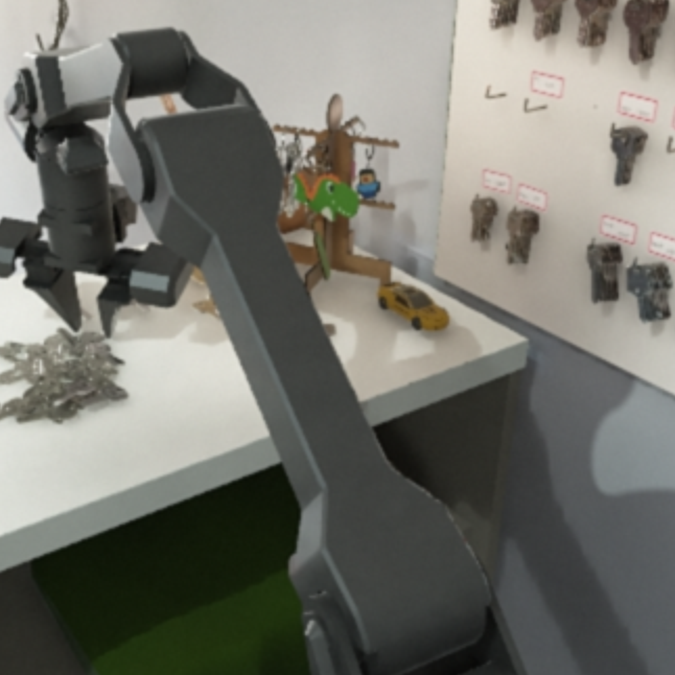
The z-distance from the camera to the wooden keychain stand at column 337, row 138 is 96.4 cm.
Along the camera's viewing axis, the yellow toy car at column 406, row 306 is 95.0 cm out.
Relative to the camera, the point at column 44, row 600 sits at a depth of 91.0 cm.
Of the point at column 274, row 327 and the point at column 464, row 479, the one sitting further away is the point at column 464, row 479.
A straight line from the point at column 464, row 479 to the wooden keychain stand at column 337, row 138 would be 37.6 cm long.
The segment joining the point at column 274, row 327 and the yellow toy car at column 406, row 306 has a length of 46.5 cm.
